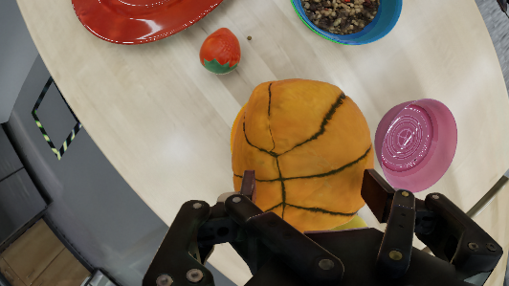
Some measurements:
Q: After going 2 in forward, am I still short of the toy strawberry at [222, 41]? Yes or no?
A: yes
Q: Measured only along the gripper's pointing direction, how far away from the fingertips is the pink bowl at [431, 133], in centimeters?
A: The approach-axis offset between the TCP and the pink bowl at [431, 133] is 11.8 cm.
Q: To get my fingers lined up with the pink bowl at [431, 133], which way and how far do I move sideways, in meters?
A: To line the gripper up with the pink bowl at [431, 133], it needs to move 0.202 m to the right.
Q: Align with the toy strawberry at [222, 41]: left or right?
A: To center on the toy strawberry at [222, 41], the arm must translate left.
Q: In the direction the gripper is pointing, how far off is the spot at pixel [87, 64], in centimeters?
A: The approach depth from the fingertips to the spot at pixel [87, 64] is about 12.5 cm.
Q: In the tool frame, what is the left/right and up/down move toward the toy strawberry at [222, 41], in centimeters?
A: The in-plane displacement from the gripper axis to the toy strawberry at [222, 41] amounts to 7.2 cm to the left and 10.2 cm up.
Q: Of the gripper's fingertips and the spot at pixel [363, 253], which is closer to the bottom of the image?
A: The spot at pixel [363, 253] is nearer the bottom of the image than the gripper's fingertips.
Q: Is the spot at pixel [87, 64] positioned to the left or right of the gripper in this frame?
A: Aligning the TCP with the spot at pixel [87, 64] requires a shift to the left.
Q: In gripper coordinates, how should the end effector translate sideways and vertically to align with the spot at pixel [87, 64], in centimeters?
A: In the end effector's frame, pointing the fingers straight at the spot at pixel [87, 64] calls for a shift of 27.6 cm to the left and 10.0 cm up.
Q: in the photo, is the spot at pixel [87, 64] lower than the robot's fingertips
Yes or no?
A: No.
